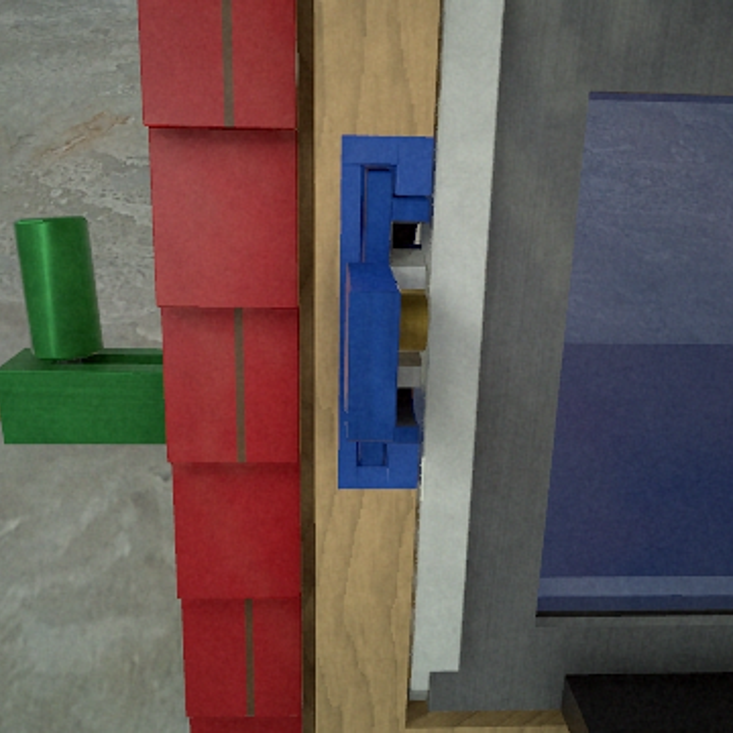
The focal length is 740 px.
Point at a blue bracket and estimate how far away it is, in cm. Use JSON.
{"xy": [373, 318], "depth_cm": 9.9}
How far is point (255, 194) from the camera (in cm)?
12.7
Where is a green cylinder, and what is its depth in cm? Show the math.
Pixel: (68, 275)
Edge pixels: (49, 215), (68, 364)
Size in pixels = √((68 - 49)² + (364 - 215)²) = 150 px
True size ≈ 3.1 cm
Distance from the camera = focal length · true size / size in pixels = 740 · 3.1 / 150 = 15.3 cm
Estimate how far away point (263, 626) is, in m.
0.155
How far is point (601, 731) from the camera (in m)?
0.133
